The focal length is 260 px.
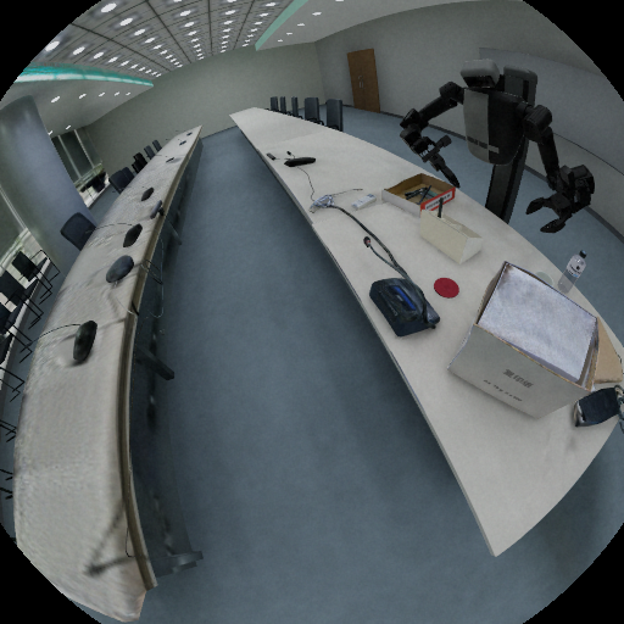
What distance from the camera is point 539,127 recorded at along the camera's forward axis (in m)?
0.497

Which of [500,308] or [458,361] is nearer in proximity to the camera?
[500,308]

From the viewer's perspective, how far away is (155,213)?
5.300ft

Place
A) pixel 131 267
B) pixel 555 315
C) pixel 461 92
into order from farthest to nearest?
pixel 131 267
pixel 461 92
pixel 555 315

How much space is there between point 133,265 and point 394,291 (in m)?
1.378

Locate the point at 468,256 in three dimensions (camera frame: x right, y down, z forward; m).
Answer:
(0.590, -0.209, 0.841)

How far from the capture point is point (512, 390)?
0.464 m

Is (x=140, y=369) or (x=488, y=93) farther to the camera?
(x=140, y=369)

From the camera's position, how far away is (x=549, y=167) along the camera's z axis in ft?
2.098

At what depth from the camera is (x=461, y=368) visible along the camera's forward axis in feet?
1.850

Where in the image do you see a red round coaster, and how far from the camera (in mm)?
[445, 287], 786 mm

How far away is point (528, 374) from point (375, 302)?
0.487 metres

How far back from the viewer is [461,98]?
75.8 cm

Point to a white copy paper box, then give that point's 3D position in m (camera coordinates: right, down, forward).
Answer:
(545, 351), at (0.485, 0.082, 0.381)

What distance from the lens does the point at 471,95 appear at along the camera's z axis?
0.670 metres

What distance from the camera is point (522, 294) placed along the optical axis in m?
0.462

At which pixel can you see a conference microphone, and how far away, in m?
(408,307), 0.685 m

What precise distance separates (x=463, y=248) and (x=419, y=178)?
0.681m

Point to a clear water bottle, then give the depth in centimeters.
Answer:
(566, 278), 63.2 centimeters

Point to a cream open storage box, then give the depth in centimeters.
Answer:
(453, 235), 79.7 centimeters

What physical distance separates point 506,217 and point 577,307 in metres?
0.969

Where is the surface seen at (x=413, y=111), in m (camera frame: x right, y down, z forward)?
(0.537, -1.059, 1.009)
